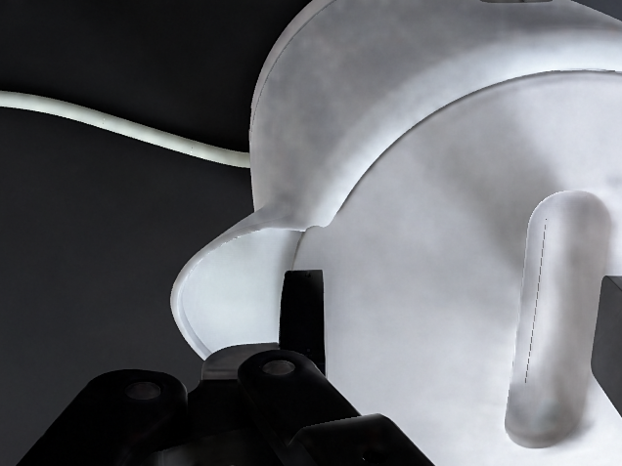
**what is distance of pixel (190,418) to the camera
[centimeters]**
approximately 11.8 cm

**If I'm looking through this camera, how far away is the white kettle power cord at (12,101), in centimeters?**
approximately 33.6 cm

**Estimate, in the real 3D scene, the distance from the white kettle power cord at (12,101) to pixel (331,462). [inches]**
approximately 11.0 in

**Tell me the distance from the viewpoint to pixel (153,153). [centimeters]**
approximately 35.2 cm

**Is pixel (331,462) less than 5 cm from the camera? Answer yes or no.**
no

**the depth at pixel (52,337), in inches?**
approximately 14.8 in

